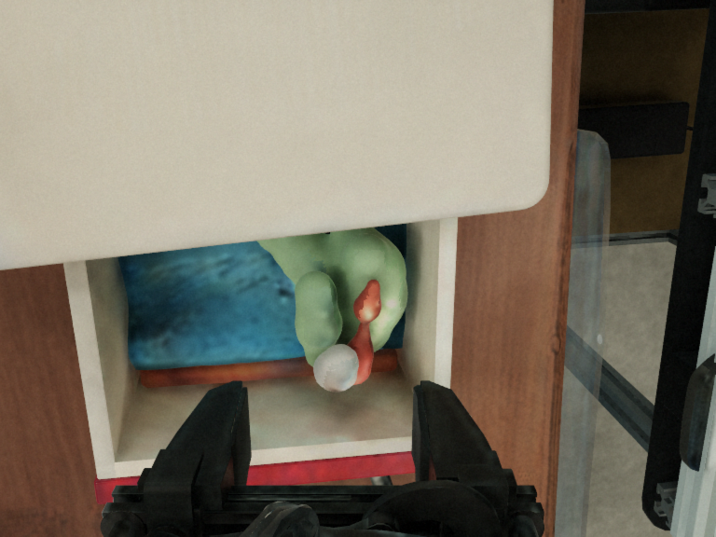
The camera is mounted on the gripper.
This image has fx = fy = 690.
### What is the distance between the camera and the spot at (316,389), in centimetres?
25.3 centimetres

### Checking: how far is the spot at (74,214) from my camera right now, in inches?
6.6 inches

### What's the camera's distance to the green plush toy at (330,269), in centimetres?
21.9 centimetres

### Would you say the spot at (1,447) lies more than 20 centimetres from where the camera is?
yes

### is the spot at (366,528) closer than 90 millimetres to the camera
no

